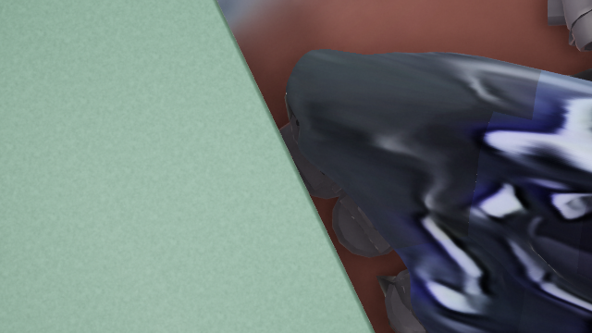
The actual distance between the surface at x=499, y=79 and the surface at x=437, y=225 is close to 11.8 centimeters.
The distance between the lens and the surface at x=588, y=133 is 63.6 centimeters.
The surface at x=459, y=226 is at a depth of 65.9 centimeters.
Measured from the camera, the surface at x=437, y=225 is 65.5 centimeters away.
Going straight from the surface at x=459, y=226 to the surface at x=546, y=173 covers 7.8 centimeters.
